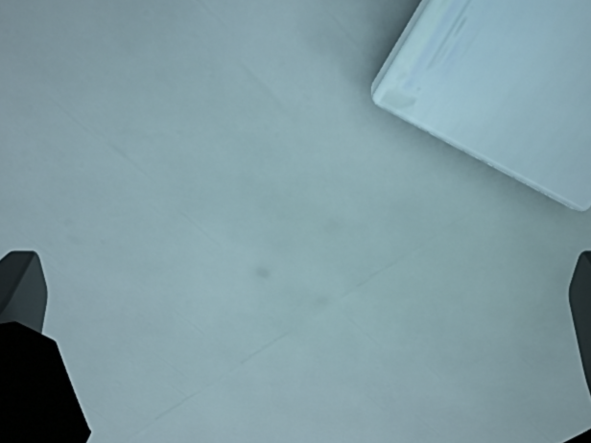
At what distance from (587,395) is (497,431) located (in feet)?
0.107

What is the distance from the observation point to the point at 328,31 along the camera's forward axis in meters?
0.191

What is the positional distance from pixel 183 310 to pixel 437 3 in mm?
128

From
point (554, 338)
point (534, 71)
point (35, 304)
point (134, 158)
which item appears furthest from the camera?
point (554, 338)

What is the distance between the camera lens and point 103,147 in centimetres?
21.5

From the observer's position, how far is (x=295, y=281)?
23.7cm

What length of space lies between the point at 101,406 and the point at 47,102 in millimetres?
119

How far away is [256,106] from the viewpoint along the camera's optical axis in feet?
0.670

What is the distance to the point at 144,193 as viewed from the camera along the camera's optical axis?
0.223 metres

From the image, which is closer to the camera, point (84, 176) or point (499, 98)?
point (499, 98)

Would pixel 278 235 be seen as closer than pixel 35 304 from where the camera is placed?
No

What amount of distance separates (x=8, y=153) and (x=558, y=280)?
161 millimetres

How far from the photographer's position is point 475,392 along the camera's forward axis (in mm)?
259

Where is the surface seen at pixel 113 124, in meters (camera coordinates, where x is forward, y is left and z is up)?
(0.210, 0.049, 0.026)

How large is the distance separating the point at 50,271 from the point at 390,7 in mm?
131

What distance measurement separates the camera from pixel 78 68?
0.661ft

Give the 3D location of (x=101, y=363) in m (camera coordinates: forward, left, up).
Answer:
(0.264, 0.065, -0.048)

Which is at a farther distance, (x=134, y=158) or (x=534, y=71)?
(x=134, y=158)

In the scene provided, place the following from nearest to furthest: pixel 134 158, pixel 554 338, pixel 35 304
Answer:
pixel 35 304 → pixel 134 158 → pixel 554 338

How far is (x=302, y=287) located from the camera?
0.238 m

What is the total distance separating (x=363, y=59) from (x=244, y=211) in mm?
57

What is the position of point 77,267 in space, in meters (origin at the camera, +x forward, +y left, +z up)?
(0.240, 0.067, -0.014)

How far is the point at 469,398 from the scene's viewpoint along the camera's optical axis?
0.855 ft
